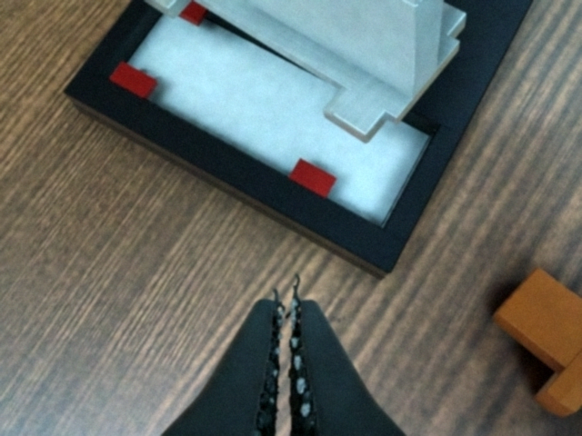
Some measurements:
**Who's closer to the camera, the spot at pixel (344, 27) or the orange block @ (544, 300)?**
The spot at pixel (344, 27).

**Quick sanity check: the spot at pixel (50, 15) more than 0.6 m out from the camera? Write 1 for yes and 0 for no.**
0

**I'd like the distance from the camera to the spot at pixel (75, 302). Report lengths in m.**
0.221 m.

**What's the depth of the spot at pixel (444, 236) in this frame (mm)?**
233 mm.

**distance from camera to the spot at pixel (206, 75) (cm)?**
24.0 cm.

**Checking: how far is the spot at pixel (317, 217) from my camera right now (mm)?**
212 mm.

